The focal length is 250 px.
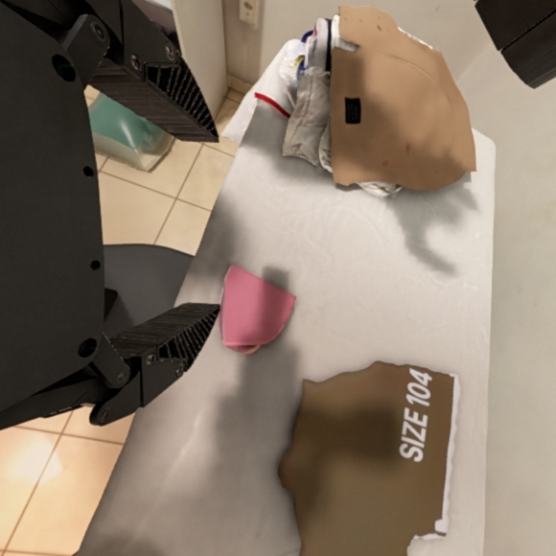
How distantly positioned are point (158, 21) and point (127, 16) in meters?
1.796

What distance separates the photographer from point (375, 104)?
31.0 centimetres

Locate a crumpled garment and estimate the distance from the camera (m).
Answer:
[318,104], 0.324 m

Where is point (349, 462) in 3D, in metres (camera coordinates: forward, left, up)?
(0.285, -0.091, -0.210)

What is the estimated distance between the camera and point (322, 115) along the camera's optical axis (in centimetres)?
33.3

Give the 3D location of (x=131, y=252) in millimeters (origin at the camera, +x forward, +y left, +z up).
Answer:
(1007, 515, 107)

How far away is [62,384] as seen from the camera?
93 millimetres

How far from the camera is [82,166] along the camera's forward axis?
6.9 cm

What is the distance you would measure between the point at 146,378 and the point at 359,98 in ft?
1.279

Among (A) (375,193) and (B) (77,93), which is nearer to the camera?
(B) (77,93)

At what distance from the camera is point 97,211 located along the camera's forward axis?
0.243 feet

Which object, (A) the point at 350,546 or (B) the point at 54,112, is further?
(A) the point at 350,546

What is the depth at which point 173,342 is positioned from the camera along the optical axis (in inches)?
5.33

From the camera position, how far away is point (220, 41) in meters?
1.202

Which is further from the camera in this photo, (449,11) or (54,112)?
(449,11)

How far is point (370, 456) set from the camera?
288mm

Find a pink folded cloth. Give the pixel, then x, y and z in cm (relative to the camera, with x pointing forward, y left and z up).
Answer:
[250, 313], at (30.1, 2.3, -3.9)

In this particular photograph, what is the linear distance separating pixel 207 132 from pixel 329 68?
0.281 m

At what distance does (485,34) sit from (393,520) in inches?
61.01
